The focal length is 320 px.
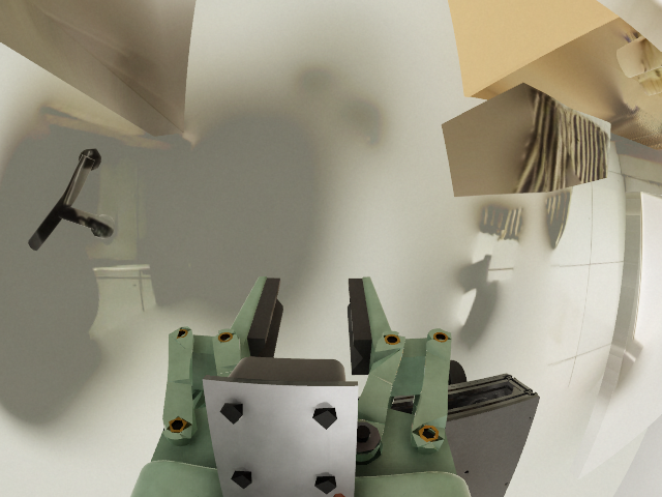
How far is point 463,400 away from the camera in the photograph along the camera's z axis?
0.652 meters

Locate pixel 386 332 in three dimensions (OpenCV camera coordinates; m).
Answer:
(0.021, 0.033, 0.121)

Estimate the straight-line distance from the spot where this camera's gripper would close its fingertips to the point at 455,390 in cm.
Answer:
64.1

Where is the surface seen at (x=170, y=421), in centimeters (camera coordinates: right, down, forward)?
(-4.9, 5.2, 7.9)

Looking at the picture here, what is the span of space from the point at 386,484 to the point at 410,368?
59mm

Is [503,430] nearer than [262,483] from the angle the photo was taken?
No

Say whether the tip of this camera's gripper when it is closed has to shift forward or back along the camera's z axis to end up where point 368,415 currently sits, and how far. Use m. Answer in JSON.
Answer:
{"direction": "back", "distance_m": 0.088}

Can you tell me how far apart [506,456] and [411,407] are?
29.7 cm

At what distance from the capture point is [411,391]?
0.405ft

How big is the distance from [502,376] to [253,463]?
2.753 ft

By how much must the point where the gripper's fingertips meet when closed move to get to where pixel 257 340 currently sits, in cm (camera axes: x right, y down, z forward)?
(-2.1, 1.2, -4.9)

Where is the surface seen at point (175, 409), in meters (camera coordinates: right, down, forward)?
(-0.049, 0.051, 0.085)

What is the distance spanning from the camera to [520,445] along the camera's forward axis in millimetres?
592

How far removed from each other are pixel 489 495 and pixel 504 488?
4.7 centimetres

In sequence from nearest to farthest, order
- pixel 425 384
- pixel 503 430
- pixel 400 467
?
pixel 400 467 → pixel 425 384 → pixel 503 430

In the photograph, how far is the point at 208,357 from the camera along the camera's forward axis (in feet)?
0.379

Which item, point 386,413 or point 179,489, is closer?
point 179,489

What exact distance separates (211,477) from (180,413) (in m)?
0.028

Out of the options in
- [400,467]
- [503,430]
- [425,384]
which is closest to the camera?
[400,467]

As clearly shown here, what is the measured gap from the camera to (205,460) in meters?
0.073

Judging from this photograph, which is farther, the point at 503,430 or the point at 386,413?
the point at 503,430

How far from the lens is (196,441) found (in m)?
0.079

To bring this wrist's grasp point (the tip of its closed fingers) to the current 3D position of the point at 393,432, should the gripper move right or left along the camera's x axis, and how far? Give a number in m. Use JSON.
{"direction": "right", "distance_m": 0.028}

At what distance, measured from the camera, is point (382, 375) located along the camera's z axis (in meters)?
0.102

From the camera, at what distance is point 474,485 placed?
22.96 inches

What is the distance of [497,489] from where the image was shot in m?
0.602
